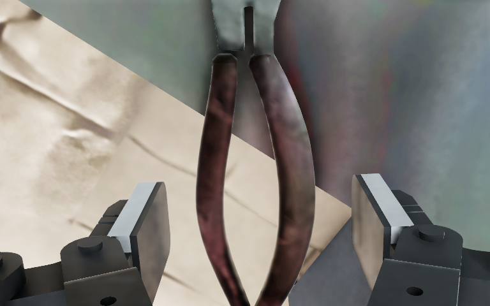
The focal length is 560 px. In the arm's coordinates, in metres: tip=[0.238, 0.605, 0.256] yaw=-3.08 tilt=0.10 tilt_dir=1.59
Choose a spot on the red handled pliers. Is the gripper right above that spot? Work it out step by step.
Red handled pliers: pixel (291, 150)
Spot straight below the gripper: (255, 12)
Gap right in the image ≈ 0.010 m
Gap up in the image ≈ 0.010 m, after correcting for the viewing angle (in raw pixels, the point is below the landing spot)
Image right, in the arm's axes = (cos(yaw), sin(yaw)) = (cos(-3.08), sin(-3.08)) = (-0.998, -0.062)
Image up, in the arm's axes = (-sin(yaw), cos(yaw)) = (0.062, -0.998)
Move = gap right × image right + gap up × image up = 0.010 × (-0.998, -0.062) + 0.010 × (0.062, -0.998) = (-0.009, -0.011) m
Goal = tip + move = (0.238, 0.605) + (-0.009, -0.011) = (0.229, 0.594) m
Length of the move = √((-0.009)² + (-0.011)²) = 0.014 m
Lined up (within 0.02 m)? 0.014 < 0.02, so yes
